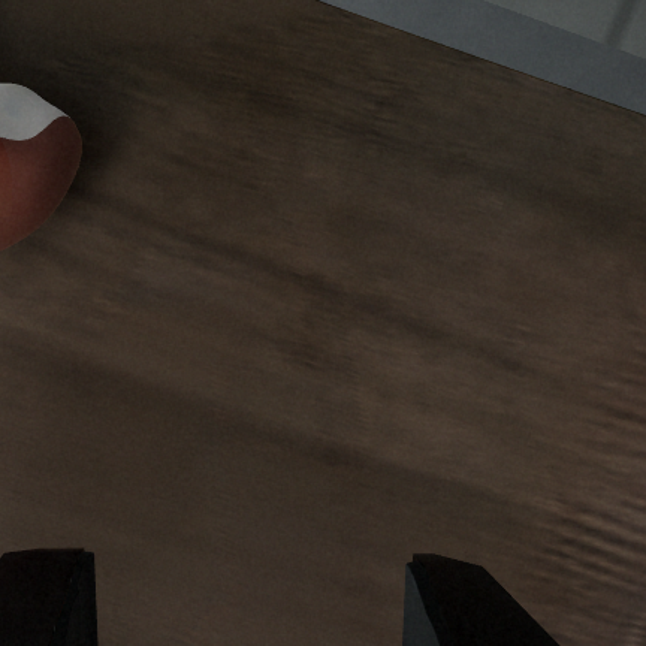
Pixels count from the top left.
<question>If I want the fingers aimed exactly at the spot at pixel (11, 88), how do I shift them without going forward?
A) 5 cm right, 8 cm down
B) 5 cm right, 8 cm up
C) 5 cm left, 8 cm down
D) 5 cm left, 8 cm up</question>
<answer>D</answer>
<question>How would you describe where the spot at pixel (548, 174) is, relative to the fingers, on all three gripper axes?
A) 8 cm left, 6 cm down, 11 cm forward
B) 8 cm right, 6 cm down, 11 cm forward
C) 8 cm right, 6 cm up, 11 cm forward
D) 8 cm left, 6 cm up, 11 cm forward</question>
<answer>C</answer>
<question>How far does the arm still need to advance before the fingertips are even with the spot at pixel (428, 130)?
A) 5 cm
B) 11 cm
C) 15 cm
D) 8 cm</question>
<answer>B</answer>
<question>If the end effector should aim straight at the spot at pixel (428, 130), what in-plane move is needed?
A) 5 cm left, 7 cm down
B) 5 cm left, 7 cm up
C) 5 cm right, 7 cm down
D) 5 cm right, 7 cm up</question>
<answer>D</answer>
